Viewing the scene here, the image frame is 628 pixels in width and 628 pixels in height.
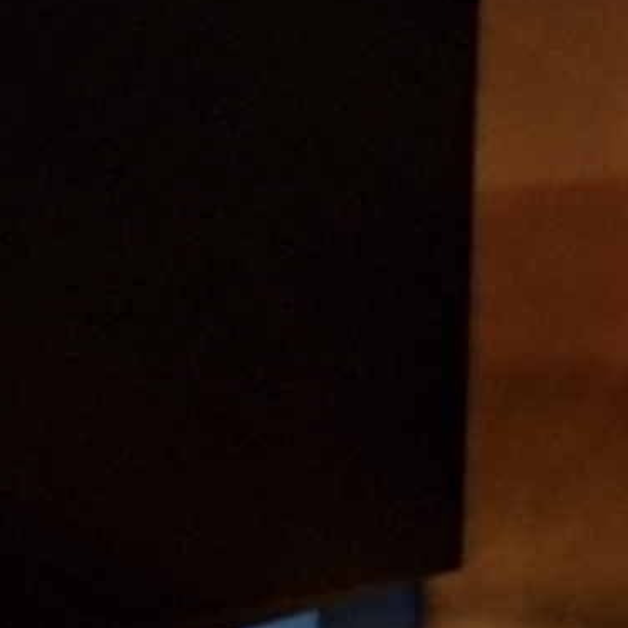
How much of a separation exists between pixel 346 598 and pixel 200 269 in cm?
2.7

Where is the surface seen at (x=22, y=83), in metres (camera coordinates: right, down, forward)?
(-0.013, -0.010, 0.064)

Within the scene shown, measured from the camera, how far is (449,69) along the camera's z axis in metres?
0.095

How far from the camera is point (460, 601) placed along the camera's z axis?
0.103 metres

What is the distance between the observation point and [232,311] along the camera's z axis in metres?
0.078

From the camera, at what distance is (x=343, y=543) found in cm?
8.9

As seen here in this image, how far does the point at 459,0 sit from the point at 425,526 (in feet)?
0.120

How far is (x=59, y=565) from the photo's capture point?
68 mm

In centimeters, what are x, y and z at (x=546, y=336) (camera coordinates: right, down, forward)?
(1.6, 0.2, 9.7)

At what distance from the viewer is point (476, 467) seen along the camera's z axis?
101 mm

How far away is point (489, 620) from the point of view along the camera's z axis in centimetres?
10.1

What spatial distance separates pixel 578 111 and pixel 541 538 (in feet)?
0.099

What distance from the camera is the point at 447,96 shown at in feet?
0.311

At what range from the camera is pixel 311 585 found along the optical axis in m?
0.086

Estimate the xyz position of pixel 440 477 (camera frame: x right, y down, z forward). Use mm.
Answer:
(9, 12, 98)
